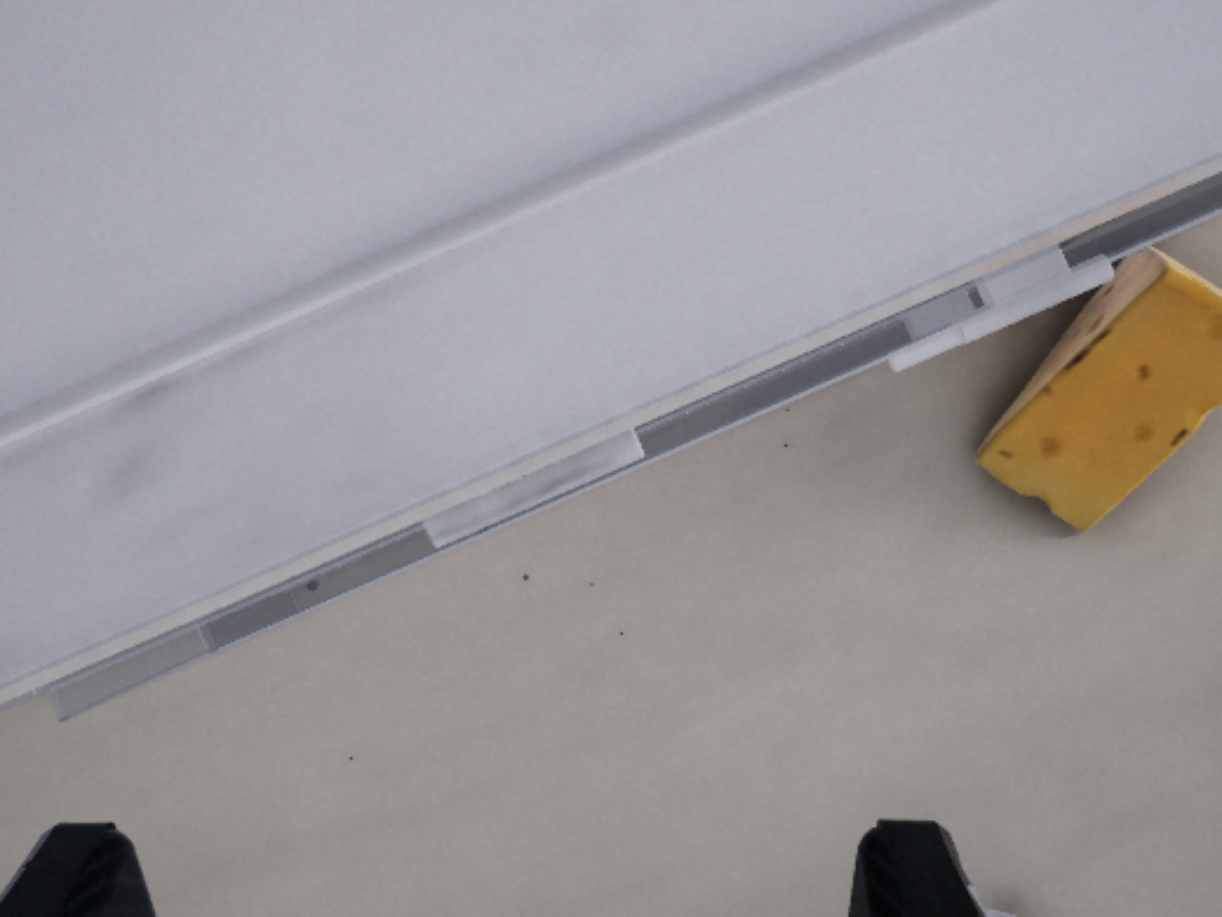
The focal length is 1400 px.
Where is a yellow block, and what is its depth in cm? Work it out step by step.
Pixel: (1152, 346)
Edge pixels: (1060, 340), (1184, 441)
Size in the image = √((1184 − 1060)² + (441 − 340)²) = 160 px
Actual size ≈ 3.9 cm
Distance = focal length × actual size ÷ size in the image = 1400 × 3.9 ÷ 160 = 34.1 cm
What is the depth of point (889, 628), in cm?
35.2
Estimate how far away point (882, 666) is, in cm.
35.2
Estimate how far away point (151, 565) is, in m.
0.121
